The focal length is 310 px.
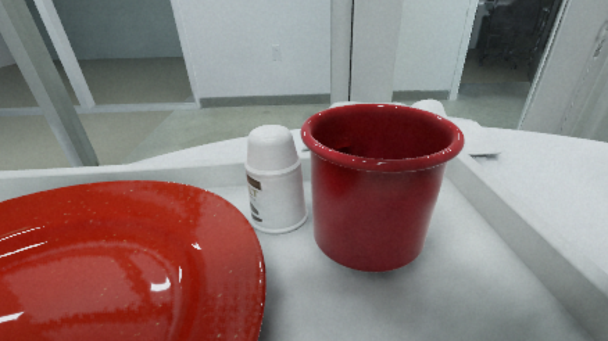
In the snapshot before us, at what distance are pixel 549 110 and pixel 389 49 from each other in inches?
28.68

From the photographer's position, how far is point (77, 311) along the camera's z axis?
0.17 metres

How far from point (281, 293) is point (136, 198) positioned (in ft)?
0.46

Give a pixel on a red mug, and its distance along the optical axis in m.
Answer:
(351, 157), 0.145 m

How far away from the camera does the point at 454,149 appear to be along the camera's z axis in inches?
5.86

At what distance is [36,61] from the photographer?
1150 mm

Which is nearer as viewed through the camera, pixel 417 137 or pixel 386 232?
pixel 386 232

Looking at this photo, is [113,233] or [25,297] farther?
[113,233]

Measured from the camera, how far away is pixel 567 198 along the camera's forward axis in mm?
254

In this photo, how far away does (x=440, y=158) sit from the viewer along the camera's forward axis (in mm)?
142

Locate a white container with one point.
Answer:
(278,191)

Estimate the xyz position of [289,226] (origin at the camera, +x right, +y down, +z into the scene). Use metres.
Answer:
(-0.010, 0.042, 0.221)

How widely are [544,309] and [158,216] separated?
24.9 cm

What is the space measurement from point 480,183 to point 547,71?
128.4cm

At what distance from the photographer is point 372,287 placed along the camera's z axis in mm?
175

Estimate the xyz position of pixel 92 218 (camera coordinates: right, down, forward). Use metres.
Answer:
(-0.153, 0.037, 0.231)

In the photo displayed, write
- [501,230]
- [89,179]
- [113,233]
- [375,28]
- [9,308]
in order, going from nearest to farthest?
[9,308] < [501,230] < [113,233] < [89,179] < [375,28]

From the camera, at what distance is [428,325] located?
15.1 cm

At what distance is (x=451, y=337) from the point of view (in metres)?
0.14
